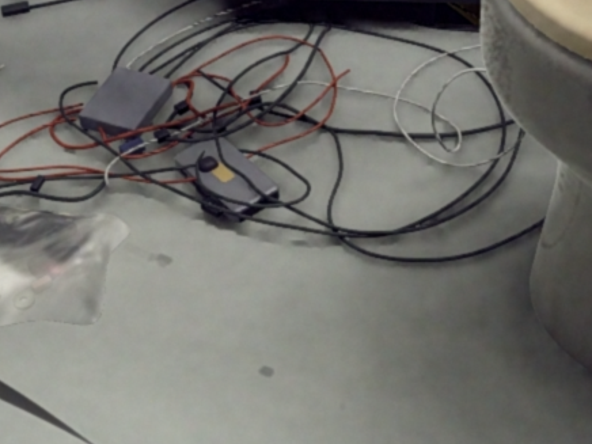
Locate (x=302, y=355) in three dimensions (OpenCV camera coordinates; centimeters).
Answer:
(0.6, 12.6, 113.7)

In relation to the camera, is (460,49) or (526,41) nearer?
(526,41)

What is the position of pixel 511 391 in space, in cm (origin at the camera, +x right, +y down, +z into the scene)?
(19.5, 15.5, 110.3)

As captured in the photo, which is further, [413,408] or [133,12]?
[133,12]

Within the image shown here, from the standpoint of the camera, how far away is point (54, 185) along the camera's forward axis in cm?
130.5

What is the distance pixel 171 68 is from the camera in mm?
1436

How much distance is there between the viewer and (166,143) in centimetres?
134.6

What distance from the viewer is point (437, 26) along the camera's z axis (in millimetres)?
1466

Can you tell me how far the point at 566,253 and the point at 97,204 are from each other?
19.84 inches

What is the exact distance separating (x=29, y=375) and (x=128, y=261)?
16.5cm

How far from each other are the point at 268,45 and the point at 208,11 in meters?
0.105

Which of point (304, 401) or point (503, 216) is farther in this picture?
point (503, 216)

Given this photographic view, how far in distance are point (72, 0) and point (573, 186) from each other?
0.789 m

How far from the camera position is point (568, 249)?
1.056 m

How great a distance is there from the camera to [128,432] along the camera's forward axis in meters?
1.081

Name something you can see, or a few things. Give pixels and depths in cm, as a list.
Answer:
- cream toilet seat [558,11]: 83.3 cm

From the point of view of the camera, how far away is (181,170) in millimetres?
1298

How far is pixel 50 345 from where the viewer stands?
1.152 metres
